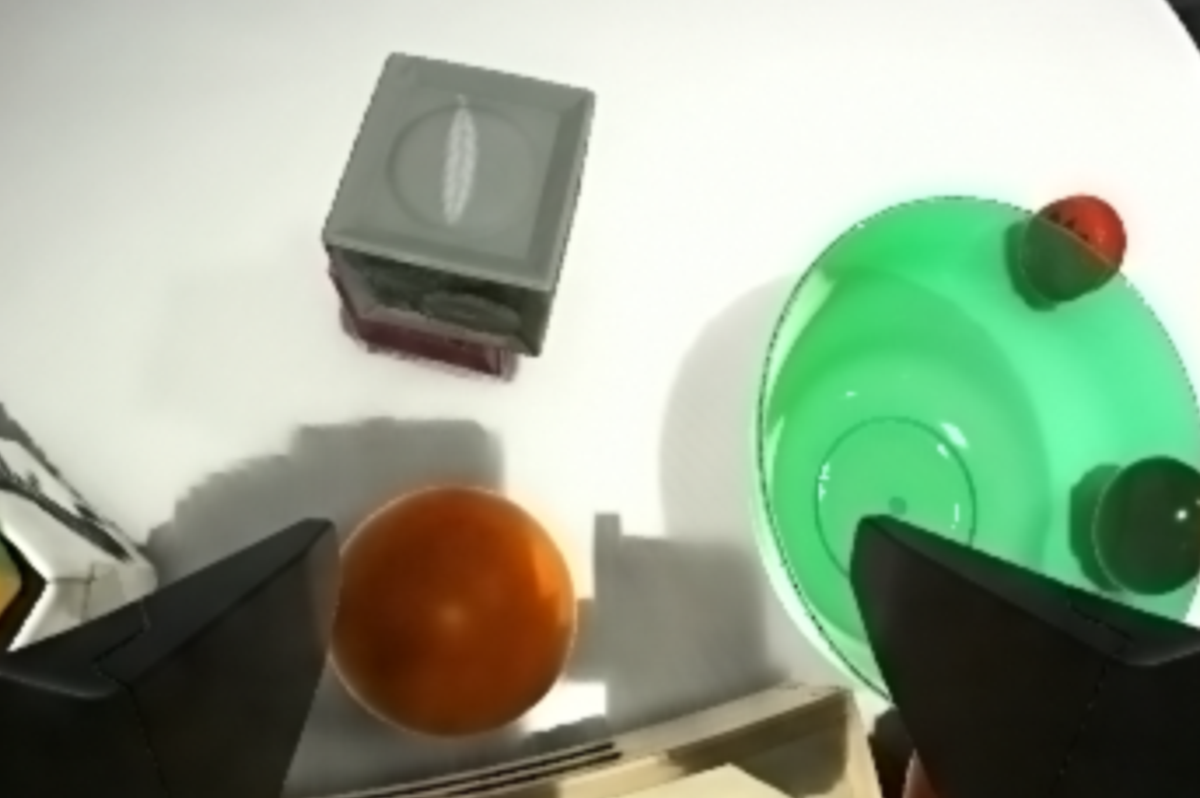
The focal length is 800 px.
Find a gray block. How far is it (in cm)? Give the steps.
Position in the image: (474, 257)
Endpoints: (343, 175), (573, 225)
Size in the image = sqrt((573 - 343)^2 + (225 - 175)^2) = 235 px
Real size: about 5.5 cm
Distance from the camera = focal length * real size / size in the image = 800 * 5.5 / 235 = 18.7 cm
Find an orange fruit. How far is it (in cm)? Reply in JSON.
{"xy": [439, 659], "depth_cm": 17.9}
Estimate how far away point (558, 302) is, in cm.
28.9
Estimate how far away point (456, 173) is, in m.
0.183
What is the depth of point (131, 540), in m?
0.251
